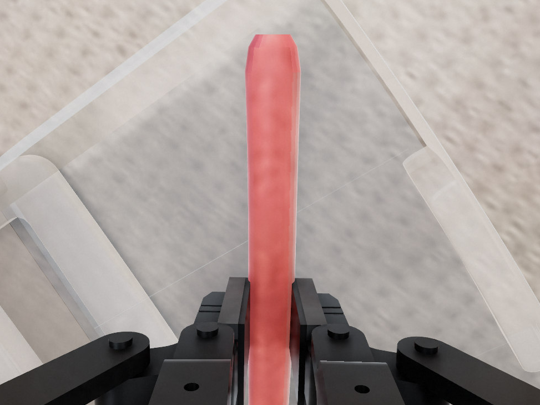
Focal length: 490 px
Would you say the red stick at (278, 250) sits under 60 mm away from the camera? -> no
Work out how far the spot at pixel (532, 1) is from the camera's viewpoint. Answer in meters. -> It's roughly 0.148 m from the lens.
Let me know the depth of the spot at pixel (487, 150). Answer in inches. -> Its depth is about 6.3 in.
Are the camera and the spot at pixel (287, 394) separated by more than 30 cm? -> no
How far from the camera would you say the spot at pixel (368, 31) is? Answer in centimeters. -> The camera is 15.8 cm from the spot at pixel (368, 31).
